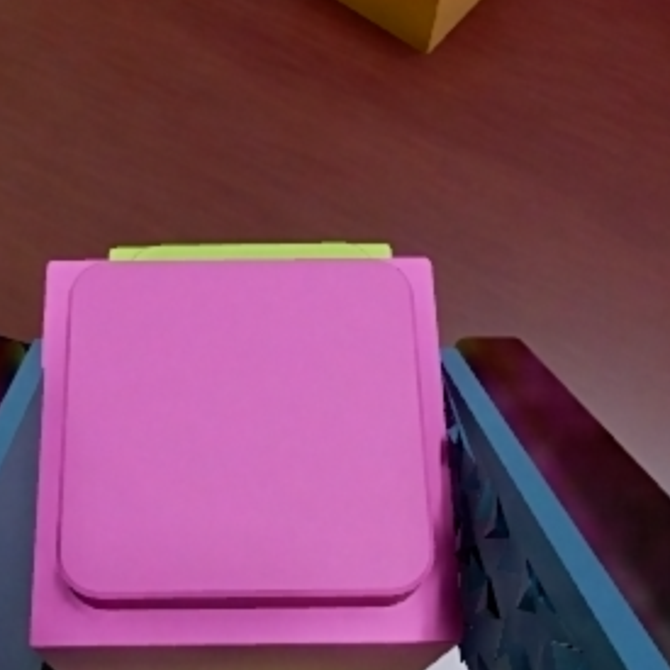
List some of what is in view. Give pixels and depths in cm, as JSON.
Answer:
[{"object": "pink brick", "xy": [303, 451], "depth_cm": 7.5}]

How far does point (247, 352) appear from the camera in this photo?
0.078 metres

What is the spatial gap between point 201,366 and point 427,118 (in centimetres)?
12.1

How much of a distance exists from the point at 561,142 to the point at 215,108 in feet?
0.197

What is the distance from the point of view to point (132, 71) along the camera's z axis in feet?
0.620

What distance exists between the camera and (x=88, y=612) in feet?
0.238

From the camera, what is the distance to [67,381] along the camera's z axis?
7.5 centimetres

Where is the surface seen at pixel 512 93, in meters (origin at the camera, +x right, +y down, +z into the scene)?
(0.031, -0.042, 0.193)

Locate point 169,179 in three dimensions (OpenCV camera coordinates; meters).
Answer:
(-0.029, -0.026, 0.179)

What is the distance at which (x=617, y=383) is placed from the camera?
0.552 feet

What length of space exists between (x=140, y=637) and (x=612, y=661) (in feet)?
0.119

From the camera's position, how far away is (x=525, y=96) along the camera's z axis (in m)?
0.192

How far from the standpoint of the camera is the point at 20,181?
0.581 ft

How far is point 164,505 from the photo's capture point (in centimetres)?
7.2
